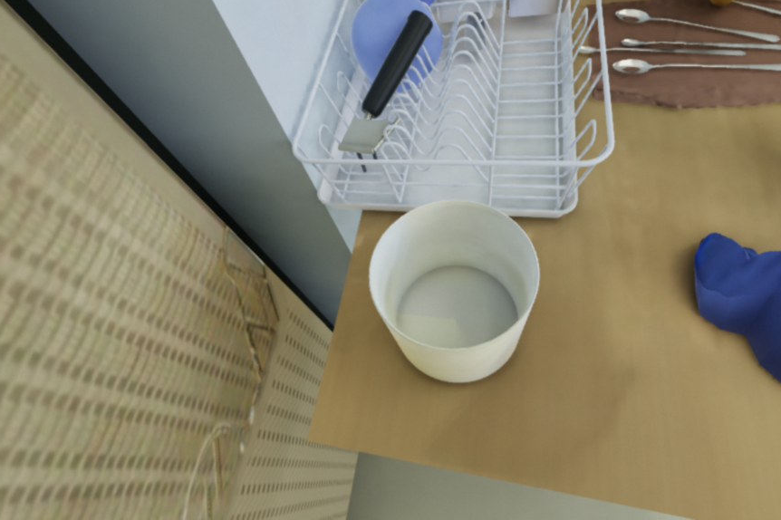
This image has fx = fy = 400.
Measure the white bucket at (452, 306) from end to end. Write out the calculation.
True size ≈ 15.5 cm
Endpoints: (417, 367), (482, 203)
Size in the image = √((482 − 417)² + (367 − 203)²) = 176 px
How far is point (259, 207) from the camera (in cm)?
57.5
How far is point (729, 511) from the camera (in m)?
0.309
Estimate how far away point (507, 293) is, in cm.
41.9
